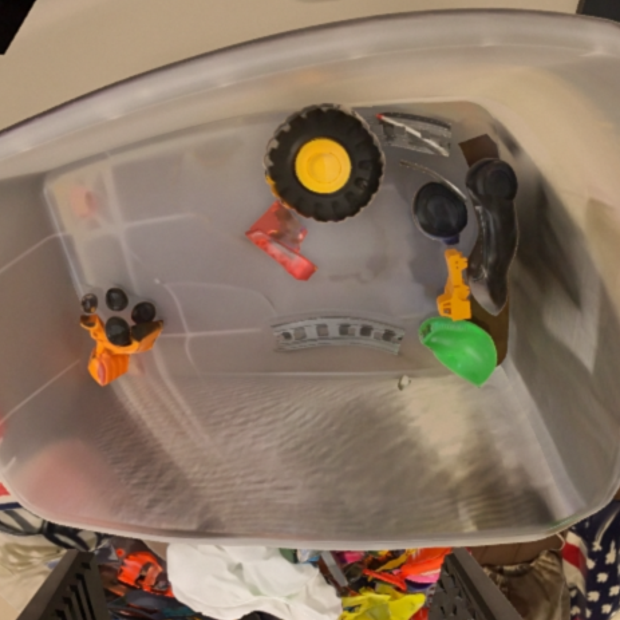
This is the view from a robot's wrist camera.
<question>Which is more close to camera, point x=497, y=528 or point x=364, y=425?</question>
<answer>point x=497, y=528</answer>
<question>how far away is the orange toy construction vehicle at x=109, y=340 from the camera in this shot
Report lengths in mm. Leave out the unit.</question>
<answer>344</answer>
<question>From where the camera sits, does the large black tyre at x=312, y=145 lie nearer than point x=457, y=55?</question>
<answer>No</answer>
<question>What depth would a depth sensor at the camera report for point x=208, y=156? Report lengths in mm. Leave out the unit.</question>
<answer>327</answer>
<question>Compare point x=210, y=150 with point x=600, y=281: which one is closer to the camera?</question>
<answer>point x=600, y=281</answer>
<question>Can you tell how far point x=125, y=284 is from the camera? Report lengths in mm. Leave out the unit.</question>
<answer>381</answer>
<question>how far is point x=600, y=281 from the orange toy construction vehicle at x=109, y=340 in real life
Report lengths in mm. Leave out the unit.</question>
<answer>366</answer>
